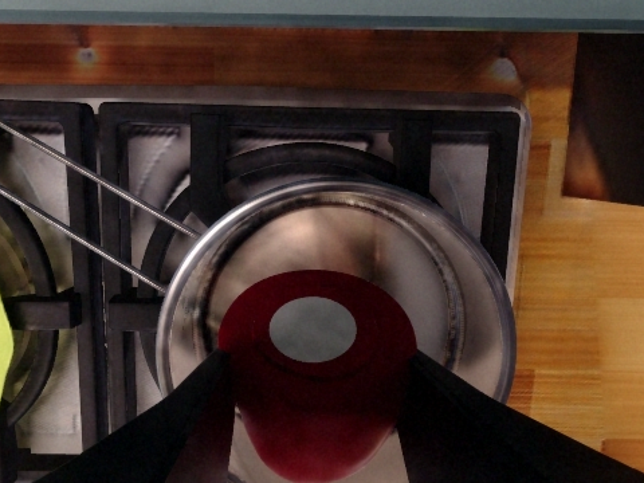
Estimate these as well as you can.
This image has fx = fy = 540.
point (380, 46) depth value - 7.5 in
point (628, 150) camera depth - 6.6 in
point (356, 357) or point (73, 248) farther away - Point (73, 248)
